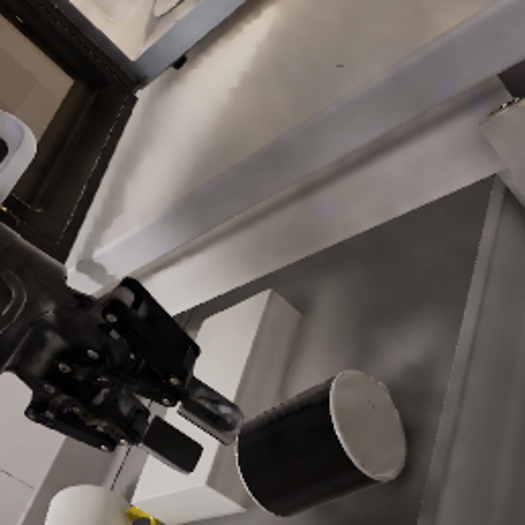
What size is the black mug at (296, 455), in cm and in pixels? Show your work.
Actual span ≈ 12.1 cm
Edges: (242, 479), (396, 413)
Apparent span = √((396 − 242)² + (479 − 413)²) = 168 px
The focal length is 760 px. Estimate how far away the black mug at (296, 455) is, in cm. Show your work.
Distance from the camera = focal length × actual span ÷ apparent span = 760 × 12.1 ÷ 168 = 54.7 cm
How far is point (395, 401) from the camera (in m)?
0.584
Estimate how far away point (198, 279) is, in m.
0.692
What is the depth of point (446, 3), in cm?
42.6
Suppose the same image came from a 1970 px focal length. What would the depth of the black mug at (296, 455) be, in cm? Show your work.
Distance from the camera = focal length × actual span ÷ apparent span = 1970 × 12.1 ÷ 168 = 141.9 cm
